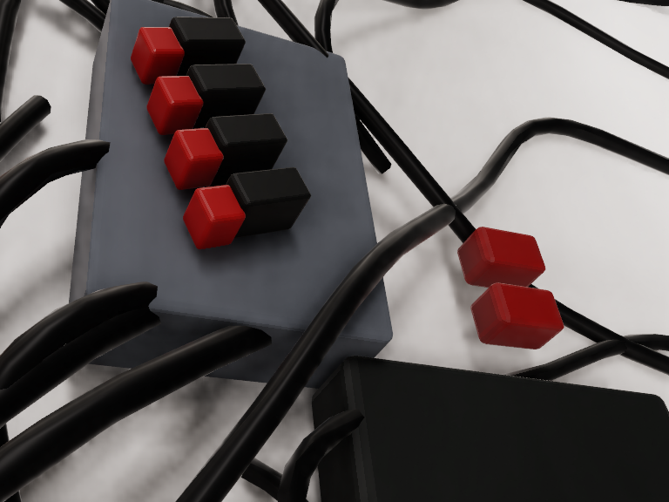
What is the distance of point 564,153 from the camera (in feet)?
0.922

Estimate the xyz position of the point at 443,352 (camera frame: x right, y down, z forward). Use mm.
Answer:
(27, 26, 202)

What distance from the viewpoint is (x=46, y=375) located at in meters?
0.126

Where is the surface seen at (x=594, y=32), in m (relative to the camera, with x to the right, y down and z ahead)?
(0.111, -0.093, 0.343)

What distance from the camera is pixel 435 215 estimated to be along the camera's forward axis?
200 mm

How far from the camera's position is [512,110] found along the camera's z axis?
283 mm

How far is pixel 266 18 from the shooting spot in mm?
253

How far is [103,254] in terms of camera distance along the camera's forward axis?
14.7 cm

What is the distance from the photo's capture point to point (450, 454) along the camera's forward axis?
16.1 cm

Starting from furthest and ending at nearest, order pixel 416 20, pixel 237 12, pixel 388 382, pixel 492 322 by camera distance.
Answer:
pixel 416 20 > pixel 237 12 > pixel 492 322 > pixel 388 382

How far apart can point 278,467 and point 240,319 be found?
3.4 cm

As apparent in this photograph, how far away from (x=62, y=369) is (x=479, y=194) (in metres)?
0.139

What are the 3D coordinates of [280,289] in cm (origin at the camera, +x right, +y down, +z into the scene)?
(-1.1, 0.8, 16.0)

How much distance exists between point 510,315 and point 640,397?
0.125 ft

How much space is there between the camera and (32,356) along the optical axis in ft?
0.411

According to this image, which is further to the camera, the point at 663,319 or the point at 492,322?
the point at 663,319

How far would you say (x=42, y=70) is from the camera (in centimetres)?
20.0

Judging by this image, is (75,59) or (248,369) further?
(75,59)

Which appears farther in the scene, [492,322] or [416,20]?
[416,20]

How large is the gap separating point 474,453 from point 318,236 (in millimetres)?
55

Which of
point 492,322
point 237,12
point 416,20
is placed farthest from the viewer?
point 416,20

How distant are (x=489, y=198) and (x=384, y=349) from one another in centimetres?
7.6

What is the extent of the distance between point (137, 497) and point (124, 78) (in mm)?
88
